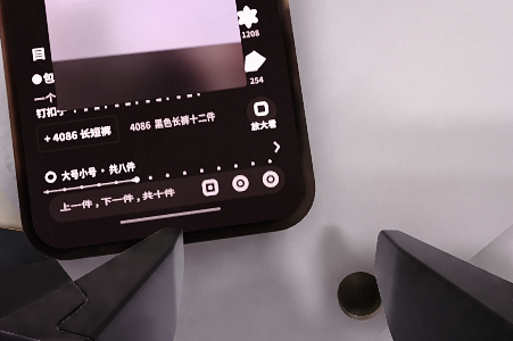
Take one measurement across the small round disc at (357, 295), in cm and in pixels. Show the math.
Actual size: about 1.5 cm
Edge pixels: (352, 272), (364, 320)
Size in the image = sqrt((364 - 352)^2 + (320 - 272)^2) = 49 px
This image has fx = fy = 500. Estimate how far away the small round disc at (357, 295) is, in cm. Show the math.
Depth = focal length * actual size / size in the image = 500 * 1.5 / 49 = 15.3 cm
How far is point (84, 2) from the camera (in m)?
0.143
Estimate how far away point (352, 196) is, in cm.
14.9
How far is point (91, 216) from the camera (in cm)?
13.9
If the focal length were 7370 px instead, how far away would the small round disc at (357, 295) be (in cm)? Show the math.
Depth = focal length * actual size / size in the image = 7370 * 1.5 / 49 = 225.6 cm
